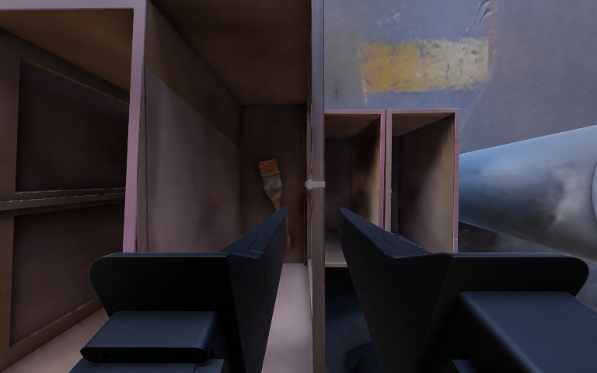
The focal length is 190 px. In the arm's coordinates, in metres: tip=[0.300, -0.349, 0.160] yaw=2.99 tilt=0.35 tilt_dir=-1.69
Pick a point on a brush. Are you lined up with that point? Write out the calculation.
Brush: at (267, 169)
Where the gripper would land: (305, 196)
Error right in the picture ≈ -0.060 m
Error up in the picture ≈ 0.041 m
Picture right, in the arm's axes = (cos(yaw), sin(yaw)) = (cos(2.99), sin(2.99)) = (-0.989, 0.151)
Picture up, in the arm's axes = (-sin(yaw), cos(yaw)) = (-0.151, -0.989)
Move = error right × picture right + error up × picture up = -0.060 × (-0.989, 0.151) + 0.041 × (-0.151, -0.989) = (0.053, -0.050) m
Target = tip + move = (0.300, -0.349) + (0.053, -0.050) = (0.353, -0.399) m
Distance to move = √(0.053² + (-0.050)²) = 0.073 m
Lined up (within 0.02 m)? 0.073 ≥ 0.02, so no
